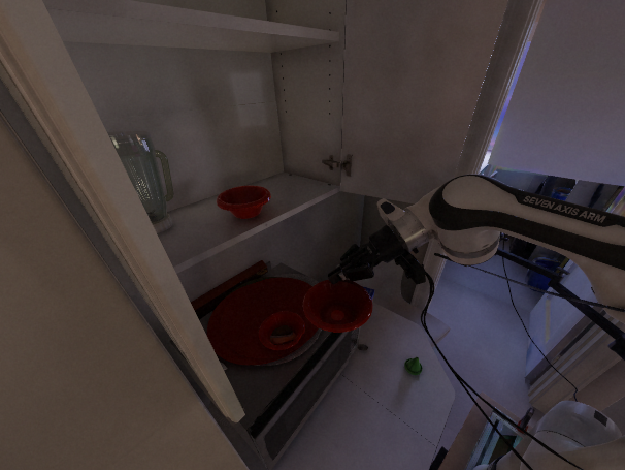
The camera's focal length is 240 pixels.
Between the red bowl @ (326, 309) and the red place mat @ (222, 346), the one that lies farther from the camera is the red place mat.
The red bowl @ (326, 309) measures 0.145 m across.
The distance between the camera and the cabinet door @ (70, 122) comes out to 0.100 m.
